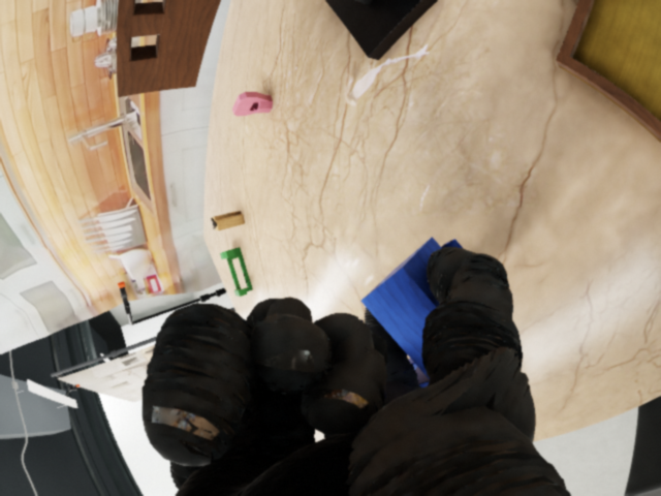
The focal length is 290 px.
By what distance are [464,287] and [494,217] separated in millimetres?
113

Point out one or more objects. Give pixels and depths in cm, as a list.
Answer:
- pink toy [244,104]: 29.7 cm
- wooden block [225,218]: 46.2 cm
- green bracket [241,292]: 51.2 cm

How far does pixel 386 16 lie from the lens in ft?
0.487

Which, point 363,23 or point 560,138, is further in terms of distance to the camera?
point 363,23

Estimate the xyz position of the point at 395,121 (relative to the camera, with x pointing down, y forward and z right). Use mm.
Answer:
(-94, 193, 48)

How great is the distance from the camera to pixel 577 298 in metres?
0.120

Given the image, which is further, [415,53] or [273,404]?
[415,53]

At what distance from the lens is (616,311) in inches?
3.94

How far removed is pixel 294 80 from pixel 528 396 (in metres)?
0.319

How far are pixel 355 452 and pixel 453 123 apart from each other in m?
0.182

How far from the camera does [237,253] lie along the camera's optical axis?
0.539 m

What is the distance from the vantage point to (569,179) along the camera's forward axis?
0.112 metres

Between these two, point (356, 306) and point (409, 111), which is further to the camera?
point (356, 306)

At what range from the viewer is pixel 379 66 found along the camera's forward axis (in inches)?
7.31

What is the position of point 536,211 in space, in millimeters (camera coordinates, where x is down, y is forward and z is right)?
(-21, 133, 118)

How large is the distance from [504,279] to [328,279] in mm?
254

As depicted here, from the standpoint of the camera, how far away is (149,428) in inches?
1.14

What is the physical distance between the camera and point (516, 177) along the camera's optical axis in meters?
0.137
